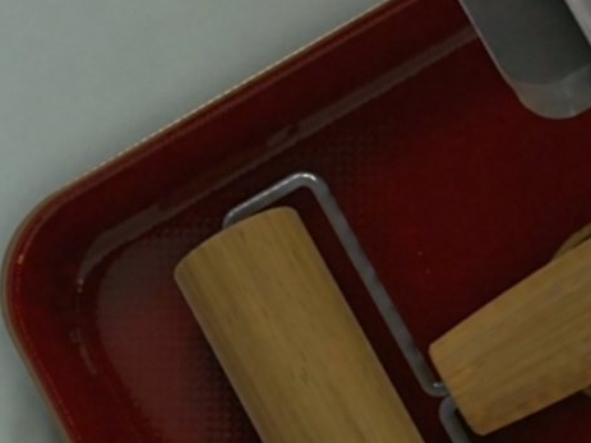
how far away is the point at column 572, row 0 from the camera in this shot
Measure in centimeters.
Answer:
29.0
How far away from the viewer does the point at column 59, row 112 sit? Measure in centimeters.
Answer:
58.7
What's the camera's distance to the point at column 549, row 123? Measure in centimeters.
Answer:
56.5
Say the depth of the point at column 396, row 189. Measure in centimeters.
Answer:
56.8
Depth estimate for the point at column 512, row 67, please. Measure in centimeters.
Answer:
31.2
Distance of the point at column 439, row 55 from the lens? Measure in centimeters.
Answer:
57.1
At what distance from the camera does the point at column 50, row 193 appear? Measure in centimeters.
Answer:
55.8
